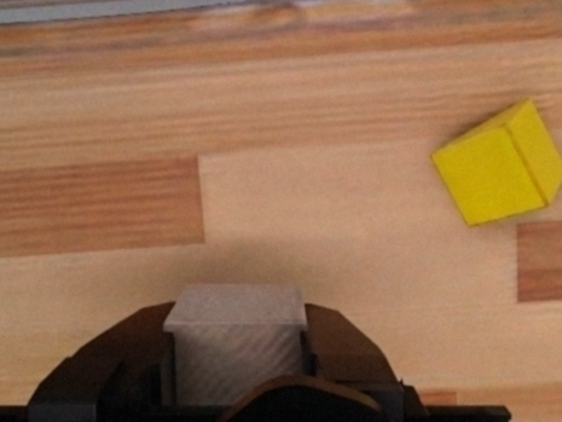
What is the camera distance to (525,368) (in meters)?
0.189

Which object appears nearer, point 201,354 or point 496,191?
point 201,354

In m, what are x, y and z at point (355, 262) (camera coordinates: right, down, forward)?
(0.026, 0.018, 0.184)

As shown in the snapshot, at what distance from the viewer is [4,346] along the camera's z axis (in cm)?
18.9

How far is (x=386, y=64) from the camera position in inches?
6.88

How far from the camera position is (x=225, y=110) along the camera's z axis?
17.7 centimetres

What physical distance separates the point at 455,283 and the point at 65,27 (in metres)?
0.158

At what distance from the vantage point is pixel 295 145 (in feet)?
0.586

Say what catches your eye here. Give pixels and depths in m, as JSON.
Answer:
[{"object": "yellow roof block", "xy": [523, 157], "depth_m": 0.158}]

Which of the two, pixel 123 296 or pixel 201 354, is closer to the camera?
pixel 201 354

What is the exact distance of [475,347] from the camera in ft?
0.617

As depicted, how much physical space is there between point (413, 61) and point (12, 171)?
0.141 m

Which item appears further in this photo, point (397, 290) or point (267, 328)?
point (397, 290)

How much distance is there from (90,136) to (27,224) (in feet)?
0.126

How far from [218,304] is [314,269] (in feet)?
0.228

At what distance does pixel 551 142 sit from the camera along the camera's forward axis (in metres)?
0.177

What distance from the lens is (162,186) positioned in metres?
0.181

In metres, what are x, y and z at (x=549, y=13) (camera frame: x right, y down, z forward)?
(0.088, -0.065, 0.172)
